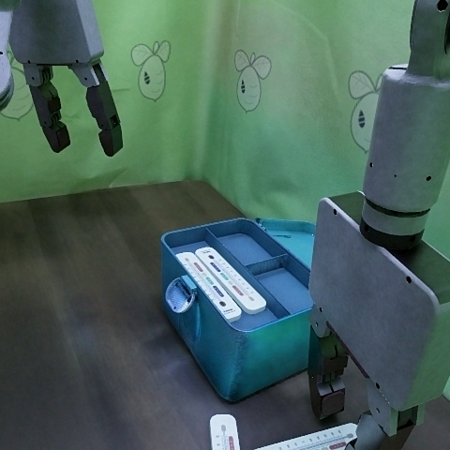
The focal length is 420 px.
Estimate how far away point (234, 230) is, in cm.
67.0
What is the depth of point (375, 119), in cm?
28.2
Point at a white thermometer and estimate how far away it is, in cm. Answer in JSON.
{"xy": [216, 261], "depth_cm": 58.9}
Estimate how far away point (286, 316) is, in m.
0.480
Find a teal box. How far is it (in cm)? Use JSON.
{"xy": [210, 338], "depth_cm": 51.0}
